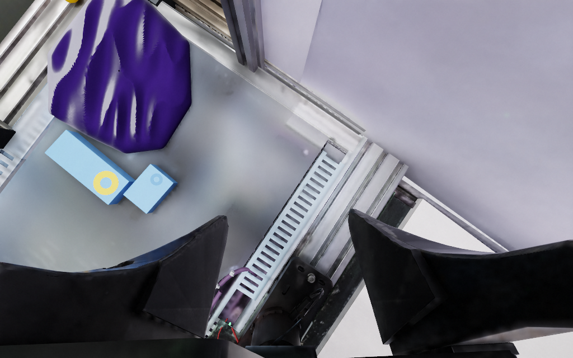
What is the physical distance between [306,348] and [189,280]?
16.3 cm

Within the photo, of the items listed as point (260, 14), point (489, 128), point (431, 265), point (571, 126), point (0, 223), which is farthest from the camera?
point (0, 223)

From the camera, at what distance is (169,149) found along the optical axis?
30.4 centimetres

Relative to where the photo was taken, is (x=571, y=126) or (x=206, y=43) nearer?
(x=571, y=126)

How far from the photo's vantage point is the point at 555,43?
0.373ft

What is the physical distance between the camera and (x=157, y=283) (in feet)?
0.235

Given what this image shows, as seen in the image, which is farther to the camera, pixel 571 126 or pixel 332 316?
pixel 332 316

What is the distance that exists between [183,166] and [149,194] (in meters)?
0.057

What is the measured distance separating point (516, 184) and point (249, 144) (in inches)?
12.69

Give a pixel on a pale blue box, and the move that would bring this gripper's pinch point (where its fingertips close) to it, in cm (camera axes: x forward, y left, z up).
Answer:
[155,184], offset (14.3, 18.1, 1.3)

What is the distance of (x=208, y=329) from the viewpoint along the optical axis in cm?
29.8

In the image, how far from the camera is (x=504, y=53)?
0.431 ft

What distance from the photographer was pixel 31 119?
29.0 centimetres

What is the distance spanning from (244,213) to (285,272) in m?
0.102

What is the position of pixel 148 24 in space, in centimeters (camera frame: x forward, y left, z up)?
(30.1, 20.1, 22.4)

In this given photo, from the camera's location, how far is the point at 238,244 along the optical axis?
0.999 ft

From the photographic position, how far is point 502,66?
0.138m

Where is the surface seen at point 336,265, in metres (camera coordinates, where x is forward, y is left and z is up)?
(0.323, -0.077, -0.134)
